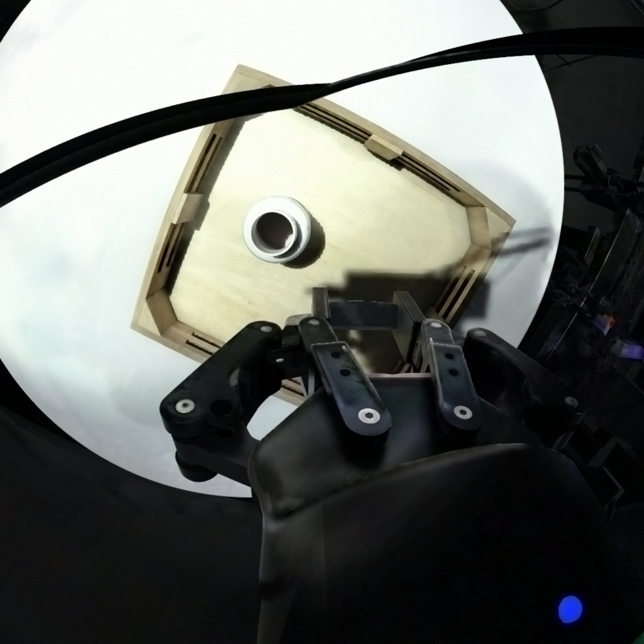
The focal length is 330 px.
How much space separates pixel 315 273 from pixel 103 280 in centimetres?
25.7

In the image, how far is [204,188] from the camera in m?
0.306

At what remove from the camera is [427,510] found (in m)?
0.036

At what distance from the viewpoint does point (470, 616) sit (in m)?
0.023

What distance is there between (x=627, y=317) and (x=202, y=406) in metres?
0.650

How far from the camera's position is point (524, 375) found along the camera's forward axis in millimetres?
100

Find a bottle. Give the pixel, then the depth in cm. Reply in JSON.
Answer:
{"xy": [287, 222], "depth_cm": 32.0}

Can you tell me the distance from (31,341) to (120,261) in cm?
23.1

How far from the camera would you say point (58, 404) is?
0.405 m

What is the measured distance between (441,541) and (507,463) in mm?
16

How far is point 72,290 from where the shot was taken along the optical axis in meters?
0.341

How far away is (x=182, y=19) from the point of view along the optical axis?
232 millimetres

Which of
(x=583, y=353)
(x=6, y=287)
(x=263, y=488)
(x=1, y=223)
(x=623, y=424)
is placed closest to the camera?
(x=263, y=488)

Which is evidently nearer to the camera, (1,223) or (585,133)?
(1,223)

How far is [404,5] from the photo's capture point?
23.5cm

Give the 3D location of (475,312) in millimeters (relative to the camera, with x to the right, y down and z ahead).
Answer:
(183, -12, 366)

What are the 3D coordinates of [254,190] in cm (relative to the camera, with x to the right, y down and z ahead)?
(-6.8, -13.1, 30.9)

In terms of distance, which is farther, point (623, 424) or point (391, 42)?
point (623, 424)
